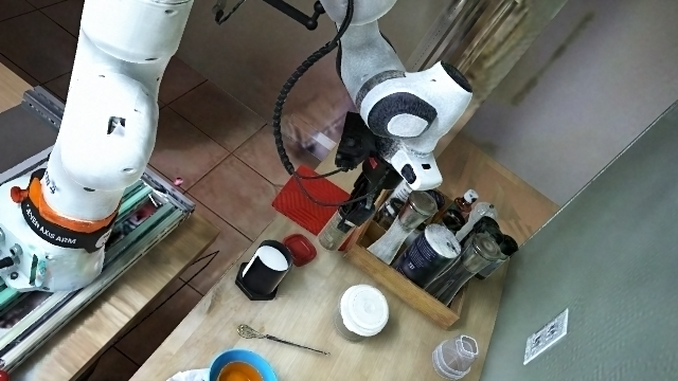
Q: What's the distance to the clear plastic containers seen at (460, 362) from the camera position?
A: 4.0 ft
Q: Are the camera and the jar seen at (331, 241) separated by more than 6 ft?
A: nope
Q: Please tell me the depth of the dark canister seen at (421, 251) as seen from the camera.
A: 4.2 ft
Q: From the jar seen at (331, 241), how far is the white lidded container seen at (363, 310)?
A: 0.5 ft
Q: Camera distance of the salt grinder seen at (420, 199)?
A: 4.1 ft
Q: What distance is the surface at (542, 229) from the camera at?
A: 5.1 ft
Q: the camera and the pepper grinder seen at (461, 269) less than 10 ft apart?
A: yep
